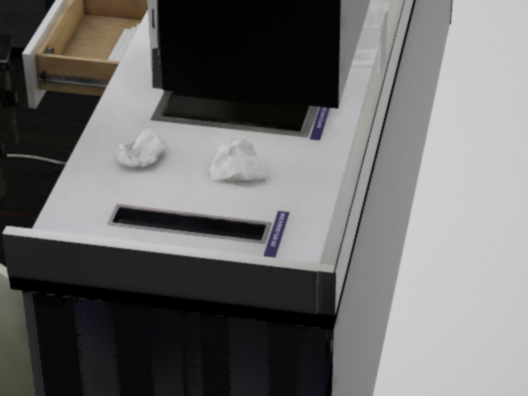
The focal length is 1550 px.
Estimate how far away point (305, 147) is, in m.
3.327
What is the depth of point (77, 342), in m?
3.082
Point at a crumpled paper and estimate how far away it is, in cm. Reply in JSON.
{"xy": [141, 158], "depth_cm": 324.6}
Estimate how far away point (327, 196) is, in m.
3.184
